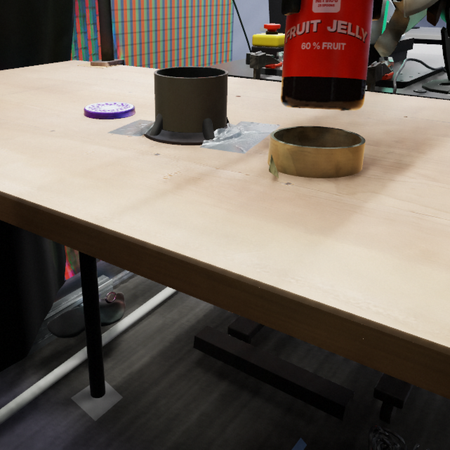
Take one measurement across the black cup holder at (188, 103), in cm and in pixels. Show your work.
Actual size: about 7.6 cm
Opposite edges: (155, 106), (226, 106)
Apparent size = 226 - 155 = 71 px
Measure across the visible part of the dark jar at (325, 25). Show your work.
Actual size: about 7.0 cm
Opposite edges: (285, 21), (371, 30)
Apparent size = sqrt((371 - 285)^2 + (30 - 21)^2) = 86 px
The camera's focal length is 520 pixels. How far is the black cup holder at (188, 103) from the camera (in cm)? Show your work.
Distance from the camera = focal length * actual size / apparent size = 520 * 7.6 / 71 = 55.7 cm
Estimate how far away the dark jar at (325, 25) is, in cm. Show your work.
Distance from the camera = focal length * actual size / apparent size = 520 * 7.0 / 86 = 42.3 cm
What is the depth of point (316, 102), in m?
0.428
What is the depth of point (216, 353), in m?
1.419
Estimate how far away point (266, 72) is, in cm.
108.7
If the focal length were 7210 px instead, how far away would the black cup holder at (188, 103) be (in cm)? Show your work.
Distance from the camera = focal length * actual size / apparent size = 7210 * 7.6 / 71 = 771.8 cm
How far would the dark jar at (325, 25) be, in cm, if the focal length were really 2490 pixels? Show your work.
Distance from the camera = focal length * actual size / apparent size = 2490 * 7.0 / 86 = 202.7 cm
